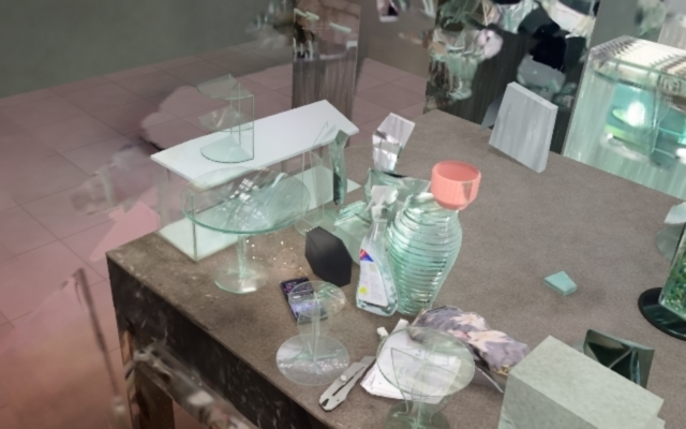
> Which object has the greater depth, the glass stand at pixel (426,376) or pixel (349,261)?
pixel (349,261)
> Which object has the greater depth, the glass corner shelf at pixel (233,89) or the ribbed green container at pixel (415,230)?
the glass corner shelf
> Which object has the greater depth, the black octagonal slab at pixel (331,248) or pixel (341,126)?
pixel (341,126)
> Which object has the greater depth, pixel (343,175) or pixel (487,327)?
pixel (343,175)
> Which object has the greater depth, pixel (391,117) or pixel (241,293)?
pixel (391,117)
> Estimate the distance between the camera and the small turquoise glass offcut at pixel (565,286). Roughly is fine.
162 cm
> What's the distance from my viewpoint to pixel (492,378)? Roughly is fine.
132 cm
